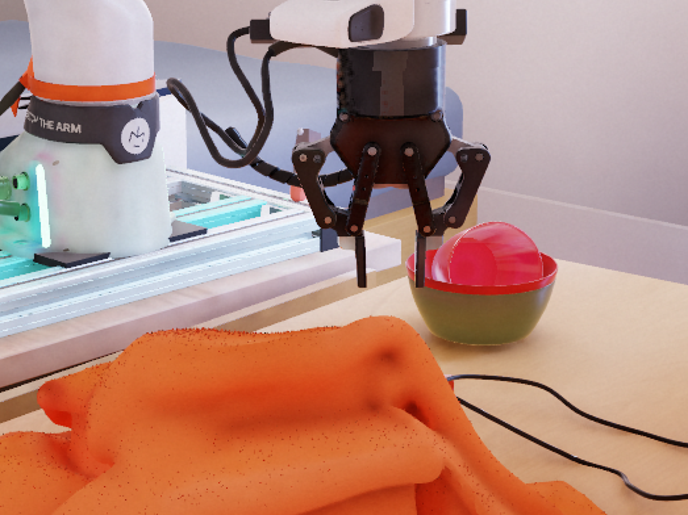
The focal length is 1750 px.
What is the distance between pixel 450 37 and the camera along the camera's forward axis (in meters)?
1.264

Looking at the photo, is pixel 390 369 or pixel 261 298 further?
pixel 261 298

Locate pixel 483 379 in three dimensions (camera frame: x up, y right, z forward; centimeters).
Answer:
(-8.5, 9.7, 123.0)

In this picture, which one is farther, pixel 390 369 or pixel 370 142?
pixel 370 142

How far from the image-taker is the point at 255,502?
838 millimetres

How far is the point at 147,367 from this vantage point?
925 mm

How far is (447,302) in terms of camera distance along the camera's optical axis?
1341 millimetres

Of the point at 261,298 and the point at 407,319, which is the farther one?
the point at 261,298

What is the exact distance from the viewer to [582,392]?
1.265 metres

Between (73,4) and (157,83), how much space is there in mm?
430

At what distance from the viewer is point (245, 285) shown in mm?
1624

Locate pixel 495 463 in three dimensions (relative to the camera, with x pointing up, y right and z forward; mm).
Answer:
(-109, 80, 936)

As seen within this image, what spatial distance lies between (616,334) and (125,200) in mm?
462

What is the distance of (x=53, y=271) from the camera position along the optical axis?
1525 mm

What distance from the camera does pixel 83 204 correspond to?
156.1 centimetres

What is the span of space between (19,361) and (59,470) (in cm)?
47.2

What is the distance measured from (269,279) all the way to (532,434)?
51.1cm
